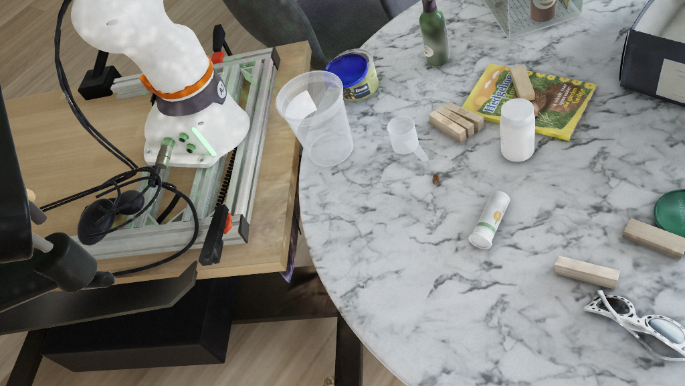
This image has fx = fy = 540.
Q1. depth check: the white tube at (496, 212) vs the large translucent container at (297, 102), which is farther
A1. The large translucent container.

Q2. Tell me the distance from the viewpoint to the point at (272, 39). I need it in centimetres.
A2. 153.0 cm.

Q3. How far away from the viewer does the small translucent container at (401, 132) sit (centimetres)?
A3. 95.7 cm.

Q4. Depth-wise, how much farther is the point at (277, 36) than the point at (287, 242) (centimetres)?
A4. 54.0 cm.

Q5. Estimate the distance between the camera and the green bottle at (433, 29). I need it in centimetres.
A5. 97.8 cm.

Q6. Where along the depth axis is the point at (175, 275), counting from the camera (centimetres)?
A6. 95.4 cm.

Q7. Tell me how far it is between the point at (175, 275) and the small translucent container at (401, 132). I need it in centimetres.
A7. 47.5 cm.

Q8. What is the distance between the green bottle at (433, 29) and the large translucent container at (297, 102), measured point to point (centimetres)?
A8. 28.4 cm.

